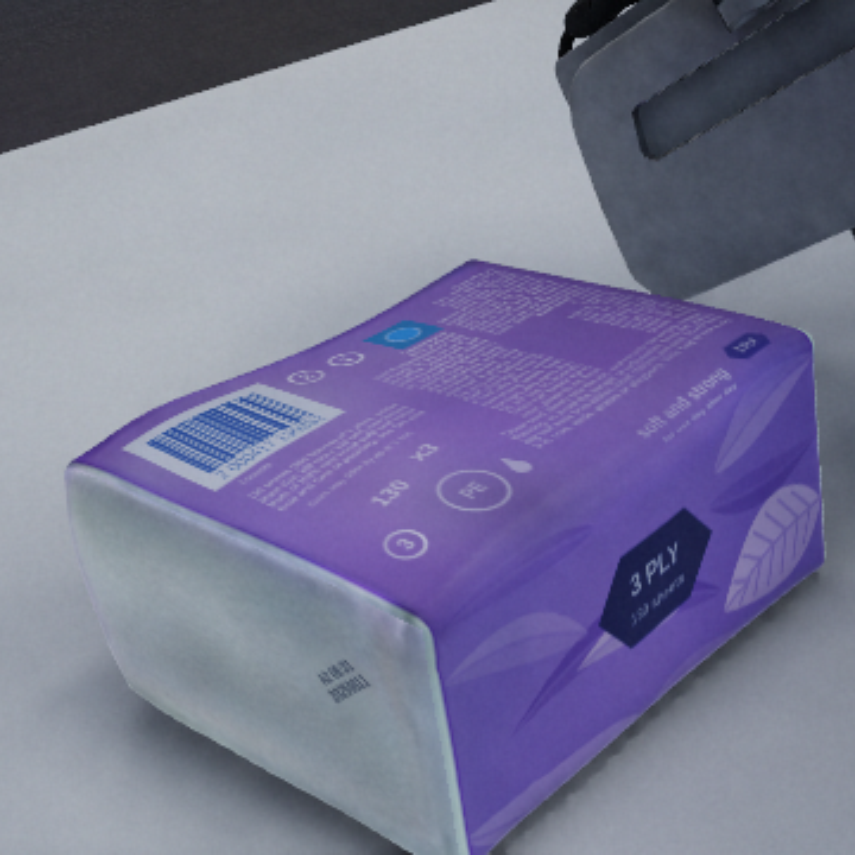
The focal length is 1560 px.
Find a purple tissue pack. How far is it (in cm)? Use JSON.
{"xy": [328, 590], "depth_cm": 27.8}
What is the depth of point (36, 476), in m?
0.48
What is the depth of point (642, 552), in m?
0.30
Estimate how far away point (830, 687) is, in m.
0.32
